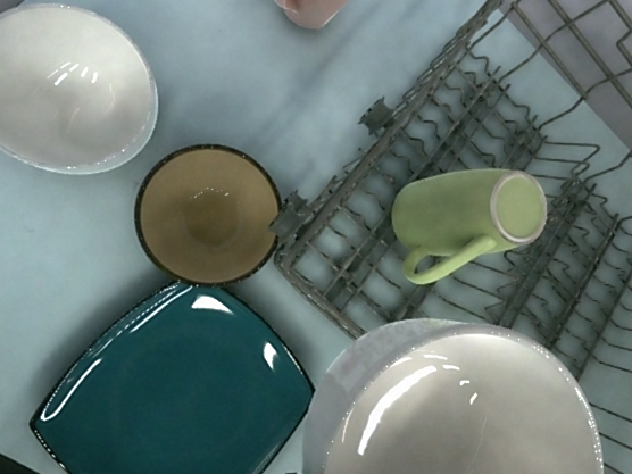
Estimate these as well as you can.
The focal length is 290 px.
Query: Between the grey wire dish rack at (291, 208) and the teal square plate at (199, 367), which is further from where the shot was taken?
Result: The teal square plate.
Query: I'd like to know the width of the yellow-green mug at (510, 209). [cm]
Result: 7.6 centimeters.
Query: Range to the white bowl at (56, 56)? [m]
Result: 0.231 meters.
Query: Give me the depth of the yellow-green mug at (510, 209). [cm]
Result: 22.2 centimeters.
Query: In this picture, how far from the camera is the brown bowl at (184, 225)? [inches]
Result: 10.4 inches.
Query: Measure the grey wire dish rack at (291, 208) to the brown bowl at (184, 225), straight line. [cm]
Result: 11.4 centimeters.
